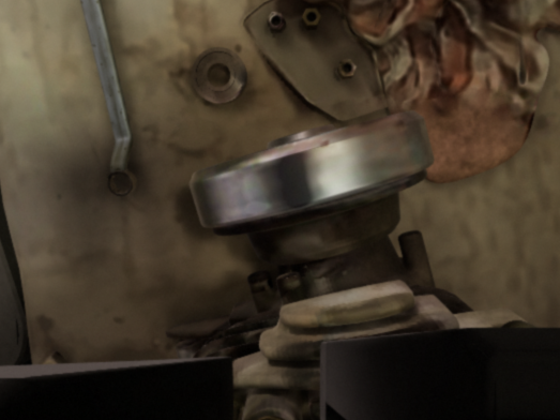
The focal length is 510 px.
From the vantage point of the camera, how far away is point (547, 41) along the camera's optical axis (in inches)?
12.88

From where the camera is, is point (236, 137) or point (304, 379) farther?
point (236, 137)

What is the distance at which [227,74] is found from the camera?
335 mm

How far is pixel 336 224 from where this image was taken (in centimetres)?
23.6

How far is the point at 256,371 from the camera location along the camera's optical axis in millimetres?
146

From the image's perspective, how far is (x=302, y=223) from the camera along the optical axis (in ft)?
0.773

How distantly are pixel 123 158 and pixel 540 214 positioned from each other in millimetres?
276

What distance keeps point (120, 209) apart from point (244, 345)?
7.90 inches

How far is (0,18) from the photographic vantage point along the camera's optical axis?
13.24 inches

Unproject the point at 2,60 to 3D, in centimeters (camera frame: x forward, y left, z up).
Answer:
(33.9, 18.2, 9.8)

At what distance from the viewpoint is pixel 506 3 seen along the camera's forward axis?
302 millimetres

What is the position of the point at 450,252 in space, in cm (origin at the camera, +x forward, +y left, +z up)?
(34.3, -11.5, -2.9)

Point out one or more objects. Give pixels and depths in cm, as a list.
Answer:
- long silver wrench (95, 26): 32.0 cm
- ball bearing (214, 59): 32.5 cm

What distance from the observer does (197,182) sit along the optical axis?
244mm

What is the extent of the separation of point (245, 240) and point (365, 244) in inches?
4.71

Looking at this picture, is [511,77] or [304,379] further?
[511,77]

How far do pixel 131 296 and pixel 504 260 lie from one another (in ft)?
0.840
